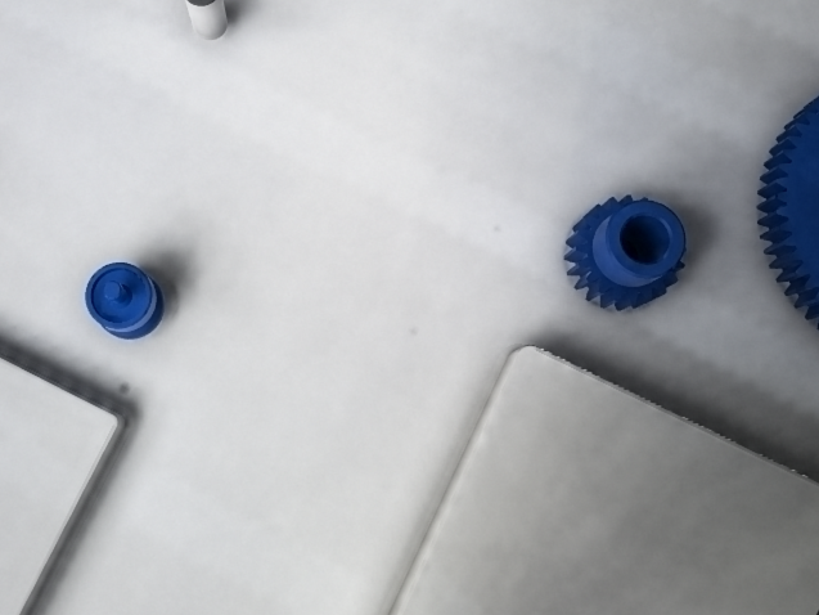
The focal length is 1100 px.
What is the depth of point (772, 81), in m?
0.239
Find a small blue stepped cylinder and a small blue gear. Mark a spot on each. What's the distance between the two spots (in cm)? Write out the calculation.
Small blue stepped cylinder: pixel (117, 291), depth ≈ 20.9 cm
Small blue gear: pixel (602, 237), depth ≈ 21.4 cm
Gap in the image plane ≈ 9.4 cm
Depth gap = 21.4 - 20.9 = 0.5 cm
Straight-line distance = √(gap in the image plane² + depth gap²) = √(9.4² + 0.5²) = 9.4 cm
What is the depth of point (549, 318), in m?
0.230
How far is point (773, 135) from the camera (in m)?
0.236
